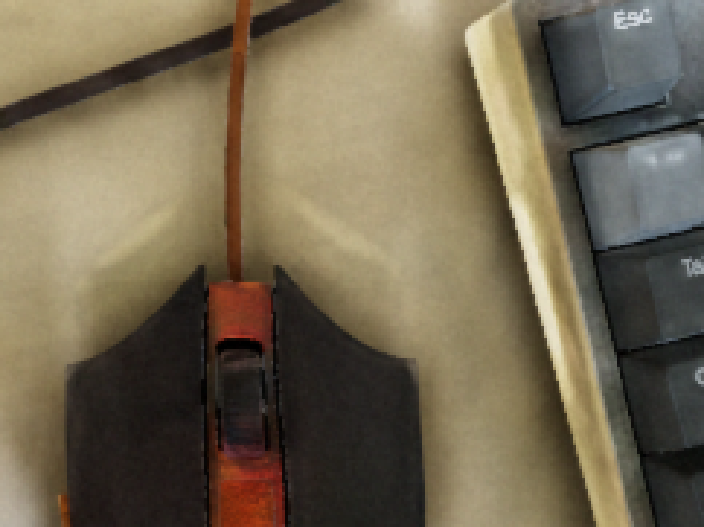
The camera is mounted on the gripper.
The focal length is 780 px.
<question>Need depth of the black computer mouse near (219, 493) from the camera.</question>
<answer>13.6 cm.</answer>
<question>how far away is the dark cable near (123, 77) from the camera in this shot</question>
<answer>15.7 cm.</answer>
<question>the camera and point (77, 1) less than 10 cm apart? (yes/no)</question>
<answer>No.</answer>
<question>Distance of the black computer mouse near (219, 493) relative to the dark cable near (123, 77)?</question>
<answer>8.6 cm.</answer>
